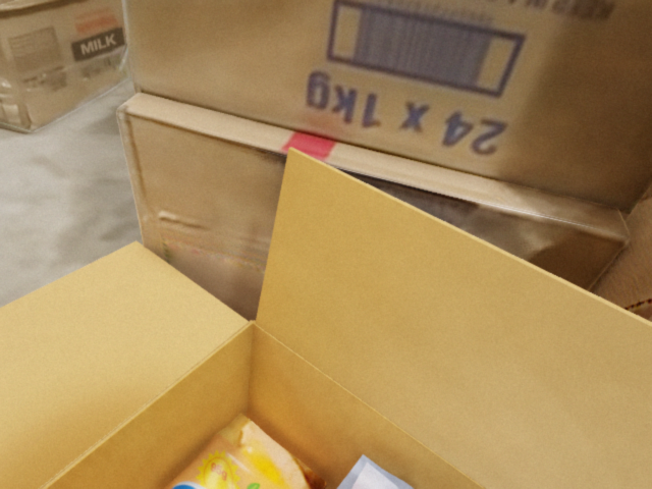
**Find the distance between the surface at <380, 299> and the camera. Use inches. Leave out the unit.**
9.2

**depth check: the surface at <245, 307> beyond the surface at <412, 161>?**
yes

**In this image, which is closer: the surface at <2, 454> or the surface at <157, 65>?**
surface at <2, 454>

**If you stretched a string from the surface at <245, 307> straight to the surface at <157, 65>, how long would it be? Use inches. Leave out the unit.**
7.5

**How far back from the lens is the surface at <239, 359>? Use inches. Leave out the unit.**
12.4

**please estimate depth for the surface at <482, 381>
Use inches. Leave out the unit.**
8.5

